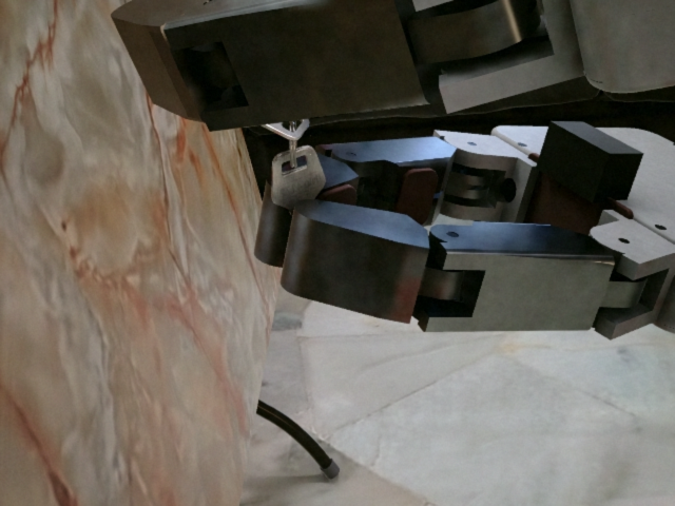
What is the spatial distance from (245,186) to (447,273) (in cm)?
97.3

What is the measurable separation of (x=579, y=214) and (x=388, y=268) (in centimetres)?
13.1

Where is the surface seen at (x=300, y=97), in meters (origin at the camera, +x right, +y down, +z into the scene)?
(-0.011, -0.044, 0.260)

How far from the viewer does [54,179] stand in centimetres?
71.1

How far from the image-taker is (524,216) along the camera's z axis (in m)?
0.461

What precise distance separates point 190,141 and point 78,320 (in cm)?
39.9

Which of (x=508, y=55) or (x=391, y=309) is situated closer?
(x=508, y=55)

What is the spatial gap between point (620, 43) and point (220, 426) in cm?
88.6

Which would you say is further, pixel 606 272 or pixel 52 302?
pixel 52 302

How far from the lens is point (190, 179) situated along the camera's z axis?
105.1cm

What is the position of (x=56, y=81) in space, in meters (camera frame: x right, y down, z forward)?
(-0.227, -0.138, 0.739)

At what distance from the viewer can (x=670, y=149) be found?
1.705 feet

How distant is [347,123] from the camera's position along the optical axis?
199.5cm

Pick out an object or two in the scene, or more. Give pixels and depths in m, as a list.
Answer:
- keys (307,175): 0.353 m

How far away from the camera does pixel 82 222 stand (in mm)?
751

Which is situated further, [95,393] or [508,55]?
[95,393]

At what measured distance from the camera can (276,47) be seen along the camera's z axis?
9.95 inches

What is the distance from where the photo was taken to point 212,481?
98.2 centimetres
